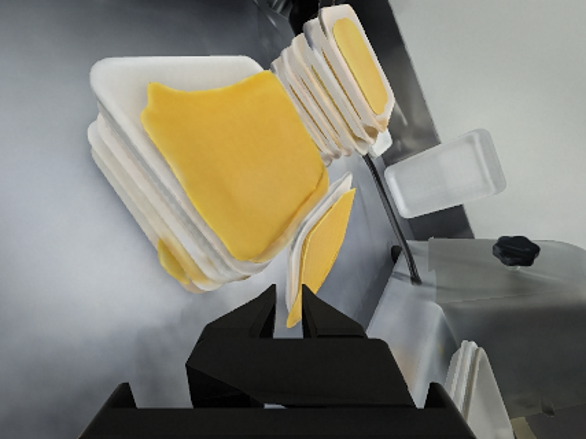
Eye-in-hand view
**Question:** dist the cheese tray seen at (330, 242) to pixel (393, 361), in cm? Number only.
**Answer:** 19.8

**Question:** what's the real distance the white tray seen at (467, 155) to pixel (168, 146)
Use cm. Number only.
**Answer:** 56.3

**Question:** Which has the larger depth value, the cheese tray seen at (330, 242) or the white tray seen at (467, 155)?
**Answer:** white tray

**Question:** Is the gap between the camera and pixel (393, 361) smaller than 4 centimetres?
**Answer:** Nope.

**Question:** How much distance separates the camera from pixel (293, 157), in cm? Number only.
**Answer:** 18.5

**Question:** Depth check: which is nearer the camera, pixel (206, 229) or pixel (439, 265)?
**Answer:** pixel (206, 229)

